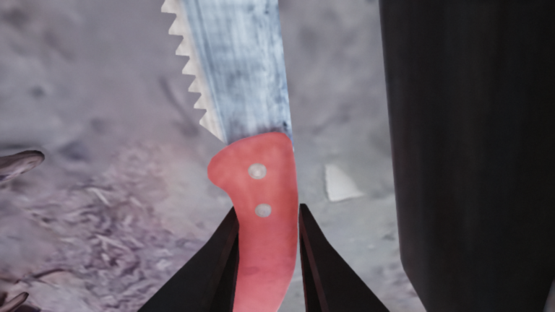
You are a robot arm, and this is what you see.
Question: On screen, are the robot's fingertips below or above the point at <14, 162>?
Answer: below

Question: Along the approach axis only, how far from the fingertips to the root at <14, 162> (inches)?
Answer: 1.3 in

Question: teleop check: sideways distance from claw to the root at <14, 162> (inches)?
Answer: 6.5 in to the left

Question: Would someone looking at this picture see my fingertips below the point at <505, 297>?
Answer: no

